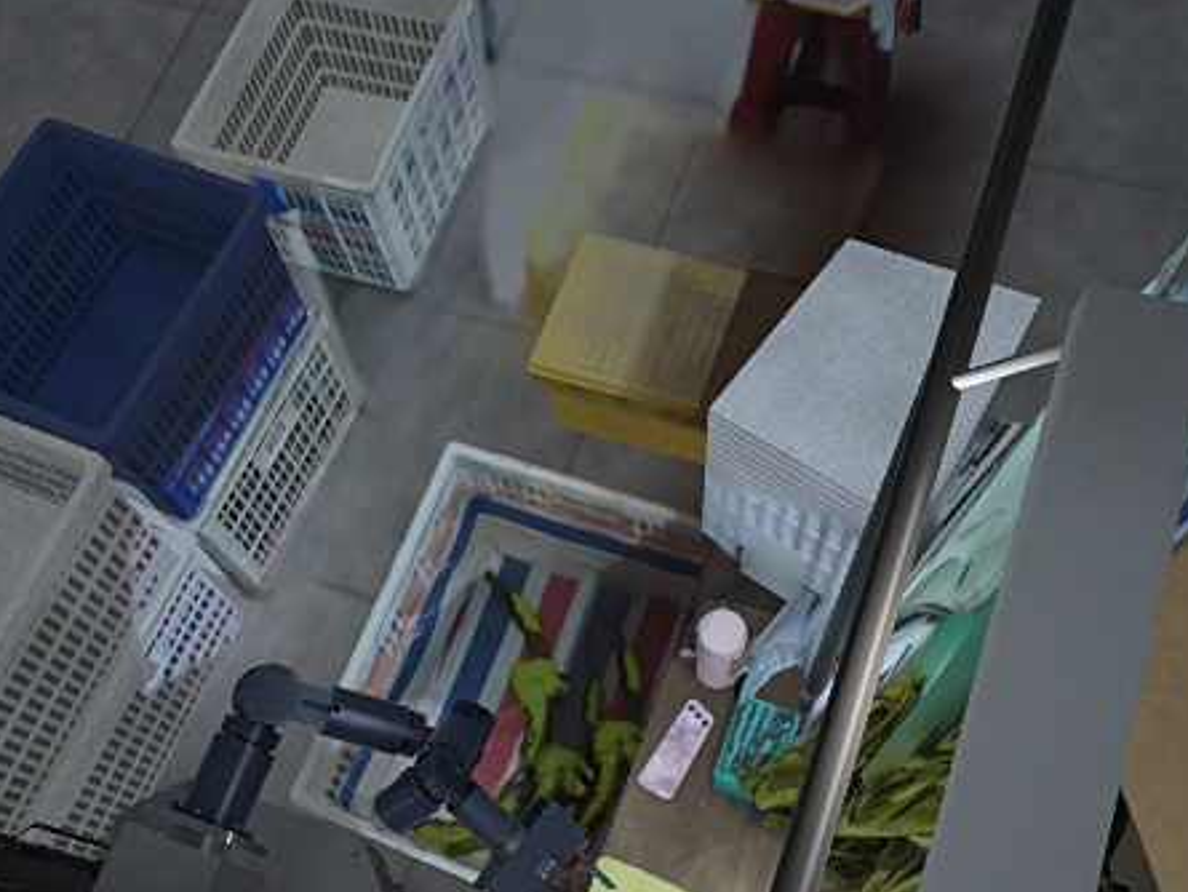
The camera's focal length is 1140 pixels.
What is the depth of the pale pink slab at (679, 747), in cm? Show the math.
Actual size: about 15.7 cm
Edges: (651, 792), (704, 709)
Apparent size = sqrt((704 - 651)^2 + (792 - 709)^2) = 98 px
Depth = focal length * actual size / apparent size = 1140 * 15.7 / 98 = 182.6 cm
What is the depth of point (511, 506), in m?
2.494
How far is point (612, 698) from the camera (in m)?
2.545
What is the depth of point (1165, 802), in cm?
126.6
